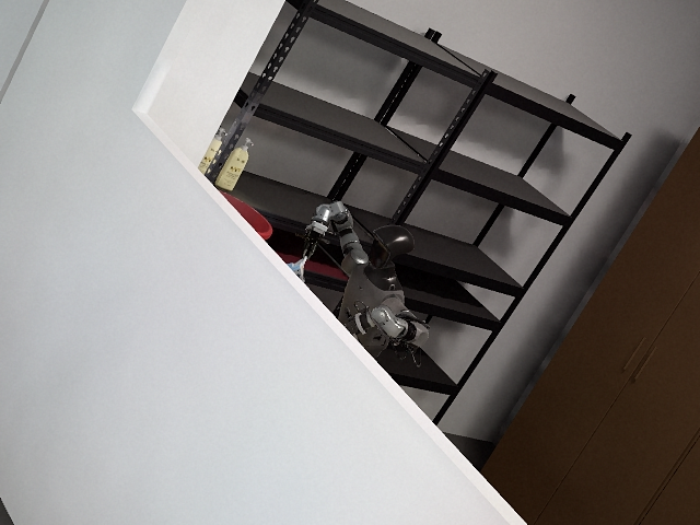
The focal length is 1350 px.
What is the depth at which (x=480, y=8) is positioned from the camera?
5530 mm

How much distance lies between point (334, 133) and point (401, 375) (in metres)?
1.371

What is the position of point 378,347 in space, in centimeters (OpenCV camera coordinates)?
(9.7, 28.5, 455.3)

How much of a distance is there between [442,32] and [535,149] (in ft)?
2.729

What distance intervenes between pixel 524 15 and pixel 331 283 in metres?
1.418

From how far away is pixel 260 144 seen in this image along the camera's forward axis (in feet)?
17.557

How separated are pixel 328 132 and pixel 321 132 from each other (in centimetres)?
3.2

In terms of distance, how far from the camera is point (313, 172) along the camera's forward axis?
554.7 centimetres

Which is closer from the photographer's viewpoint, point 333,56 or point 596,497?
point 333,56

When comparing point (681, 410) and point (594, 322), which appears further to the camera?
point (594, 322)

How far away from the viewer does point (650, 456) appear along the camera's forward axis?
5570mm

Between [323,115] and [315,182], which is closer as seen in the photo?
[323,115]

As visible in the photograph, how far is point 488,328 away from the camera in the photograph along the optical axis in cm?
594.6

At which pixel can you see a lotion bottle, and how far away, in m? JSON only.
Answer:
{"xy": [240, 162], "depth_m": 4.857}

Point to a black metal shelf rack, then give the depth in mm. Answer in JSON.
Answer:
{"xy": [302, 107], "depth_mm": 4943}

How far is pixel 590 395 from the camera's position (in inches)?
231.31

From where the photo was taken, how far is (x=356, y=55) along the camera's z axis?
5.351 meters

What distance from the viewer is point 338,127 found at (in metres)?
4.960

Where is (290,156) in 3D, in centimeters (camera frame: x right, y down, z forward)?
(-24.0, -42.5, 545.1)
